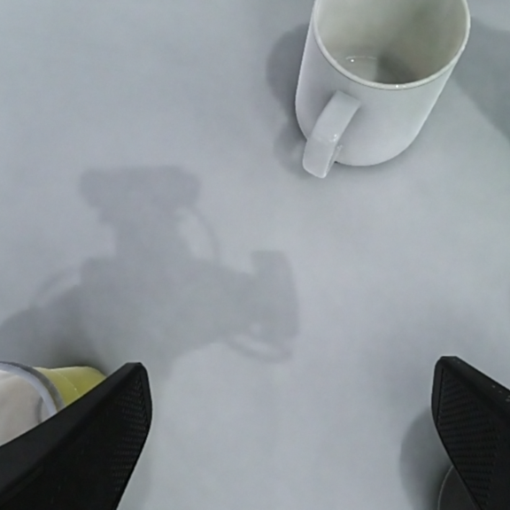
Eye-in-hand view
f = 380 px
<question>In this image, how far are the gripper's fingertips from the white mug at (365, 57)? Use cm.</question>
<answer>26.0</answer>
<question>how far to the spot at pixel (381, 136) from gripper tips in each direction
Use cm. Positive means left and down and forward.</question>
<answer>-5.9, -7.5, 14.5</answer>
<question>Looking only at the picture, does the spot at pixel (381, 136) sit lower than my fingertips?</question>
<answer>no</answer>
